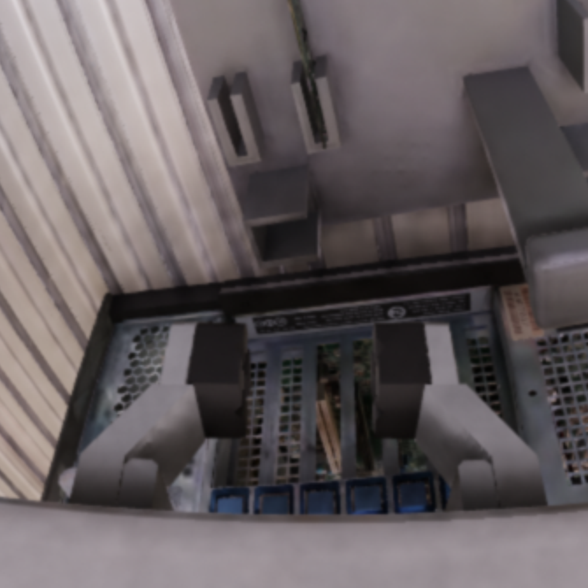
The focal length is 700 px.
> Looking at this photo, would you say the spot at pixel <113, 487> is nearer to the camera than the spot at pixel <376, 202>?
yes
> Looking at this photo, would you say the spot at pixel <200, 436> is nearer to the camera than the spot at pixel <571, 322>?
yes
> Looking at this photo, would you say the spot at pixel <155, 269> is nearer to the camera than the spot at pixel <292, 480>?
yes
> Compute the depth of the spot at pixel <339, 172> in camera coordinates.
about 33.4 centimeters
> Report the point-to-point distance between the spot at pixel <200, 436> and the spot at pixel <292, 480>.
about 34.9 centimeters
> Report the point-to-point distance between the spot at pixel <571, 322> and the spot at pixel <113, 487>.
about 15.1 centimeters
